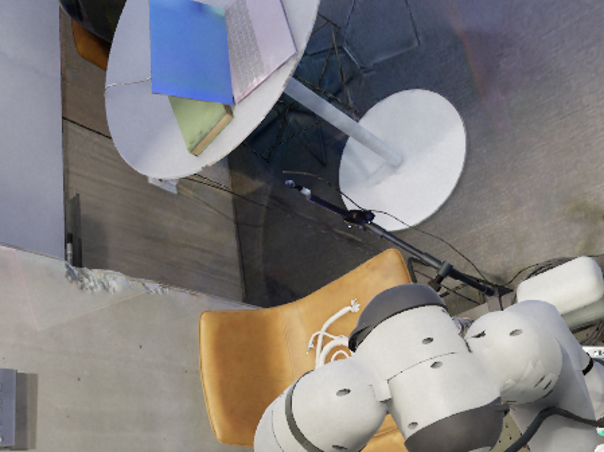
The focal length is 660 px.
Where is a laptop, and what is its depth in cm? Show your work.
Location: (213, 53)
Edges: (149, 46), (294, 42)
Span in pixels = √((294 - 149)² + (46 - 42)²) = 145 px
Real span ≈ 35.6 cm
Distance from the camera = focal length × real span / span in pixels = 660 × 35.6 / 145 = 162.0 cm
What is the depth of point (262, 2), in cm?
167.4
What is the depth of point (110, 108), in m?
2.041
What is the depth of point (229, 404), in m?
1.646
